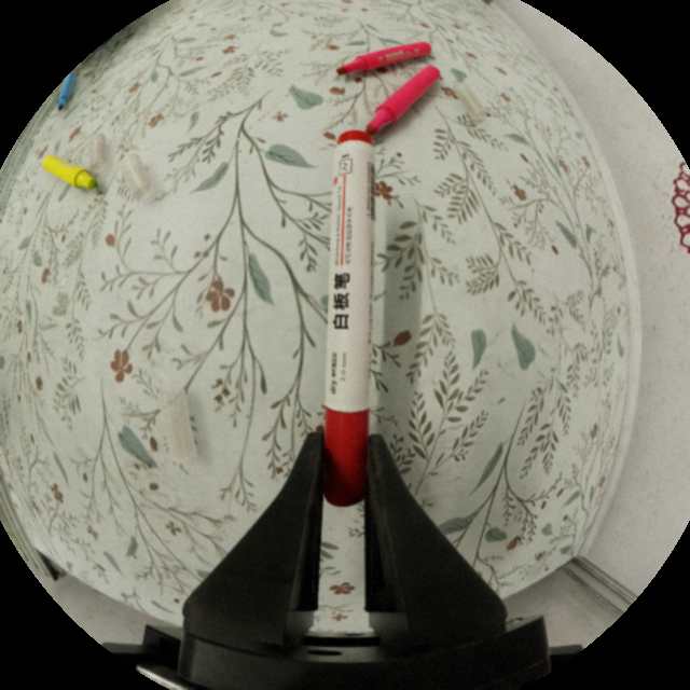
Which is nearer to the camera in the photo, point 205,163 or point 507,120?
point 205,163

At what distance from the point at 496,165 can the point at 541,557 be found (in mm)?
375

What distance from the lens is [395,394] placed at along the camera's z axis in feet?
0.447

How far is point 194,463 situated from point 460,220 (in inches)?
8.31

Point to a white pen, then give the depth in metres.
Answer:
[353, 220], 0.082 metres

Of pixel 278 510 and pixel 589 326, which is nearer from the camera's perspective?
pixel 278 510

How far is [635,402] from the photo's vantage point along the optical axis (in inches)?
7.20

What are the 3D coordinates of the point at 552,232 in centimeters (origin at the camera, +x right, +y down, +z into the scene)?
(16.3, -8.9, 15.2)

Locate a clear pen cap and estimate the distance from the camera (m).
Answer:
(477, 109), 0.129 m

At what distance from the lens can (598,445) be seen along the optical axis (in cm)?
16.7

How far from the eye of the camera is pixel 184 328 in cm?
12.2

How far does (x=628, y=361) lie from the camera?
0.565ft

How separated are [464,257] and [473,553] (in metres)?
0.219

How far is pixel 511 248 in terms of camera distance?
5.73 inches

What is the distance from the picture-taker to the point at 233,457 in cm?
12.6

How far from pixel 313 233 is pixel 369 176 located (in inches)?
2.10

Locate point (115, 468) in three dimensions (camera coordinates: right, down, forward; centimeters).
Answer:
(-14.9, 8.0, 11.5)

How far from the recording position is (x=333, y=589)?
0.440 feet

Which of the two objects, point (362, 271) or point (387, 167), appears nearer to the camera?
point (362, 271)

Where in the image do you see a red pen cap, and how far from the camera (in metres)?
(340,444), 0.086 metres

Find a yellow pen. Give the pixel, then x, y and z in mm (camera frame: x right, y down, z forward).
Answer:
(92, 182), at (-172, -110, 97)
